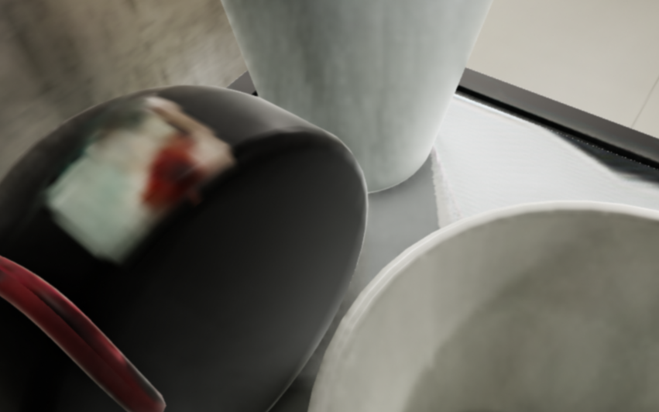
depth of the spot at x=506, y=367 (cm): 14
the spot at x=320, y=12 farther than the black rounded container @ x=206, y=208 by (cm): 4
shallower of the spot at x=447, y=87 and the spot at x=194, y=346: spot at x=194, y=346
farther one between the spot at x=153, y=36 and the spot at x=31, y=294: spot at x=153, y=36
